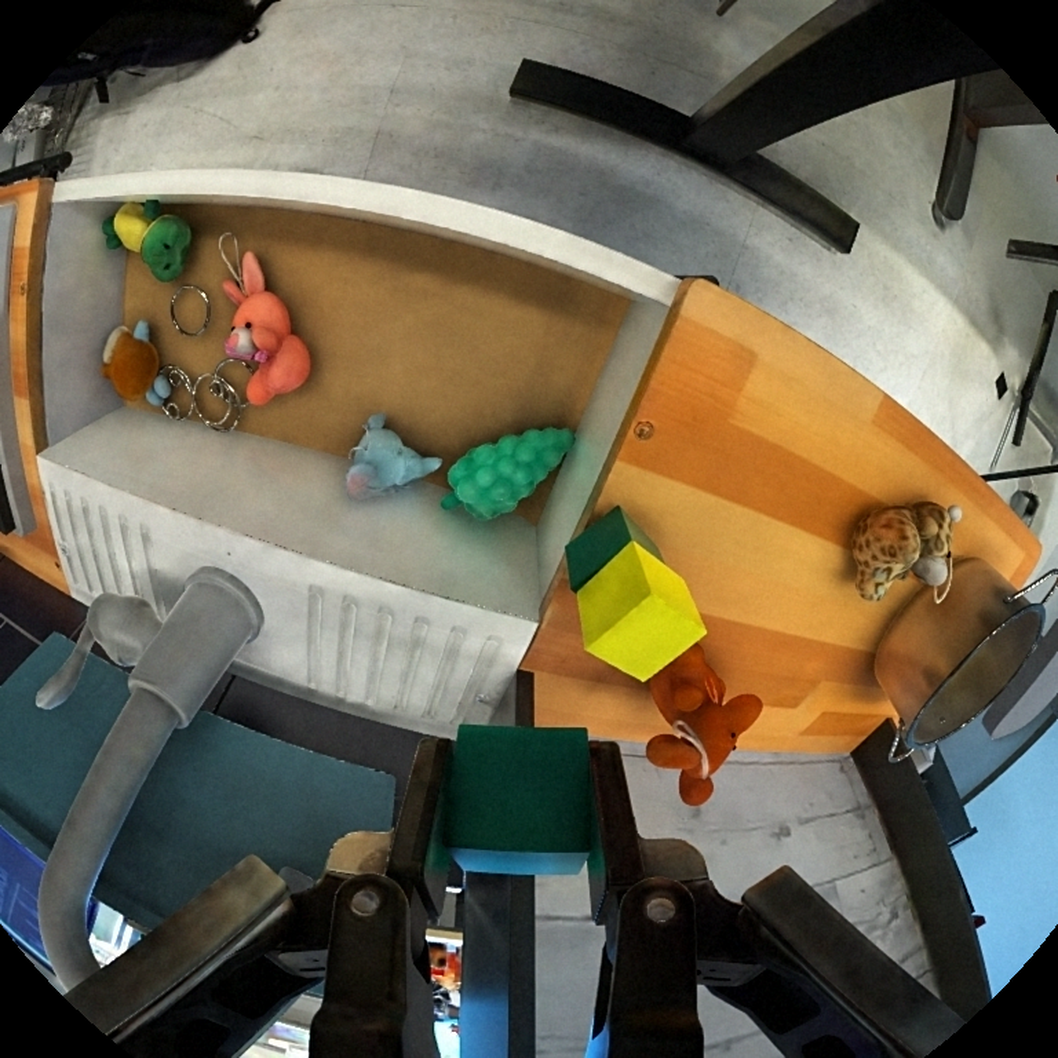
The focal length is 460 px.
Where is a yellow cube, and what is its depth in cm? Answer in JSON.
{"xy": [613, 606], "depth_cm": 14.0}
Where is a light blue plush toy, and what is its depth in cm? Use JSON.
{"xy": [379, 451], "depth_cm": 24.7}
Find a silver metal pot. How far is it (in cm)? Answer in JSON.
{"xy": [940, 679], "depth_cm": 17.0}
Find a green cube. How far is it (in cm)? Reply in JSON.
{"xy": [547, 812], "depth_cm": 7.8}
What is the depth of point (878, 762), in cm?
27.7
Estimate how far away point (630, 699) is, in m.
0.244
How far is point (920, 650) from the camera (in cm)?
19.0
